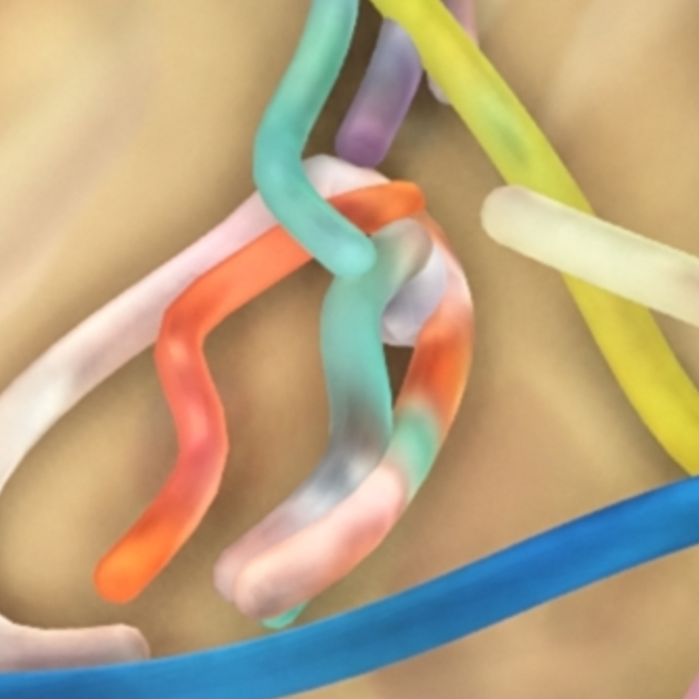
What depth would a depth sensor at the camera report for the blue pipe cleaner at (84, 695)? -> Its depth is about 0.340 m.
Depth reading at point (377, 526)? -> About 0.346 m.
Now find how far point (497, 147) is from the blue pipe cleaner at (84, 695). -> That's roughly 0.087 m.
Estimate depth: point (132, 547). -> About 0.351 m.
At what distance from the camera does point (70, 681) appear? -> I'd say 0.341 m.
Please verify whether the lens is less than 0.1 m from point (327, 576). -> no
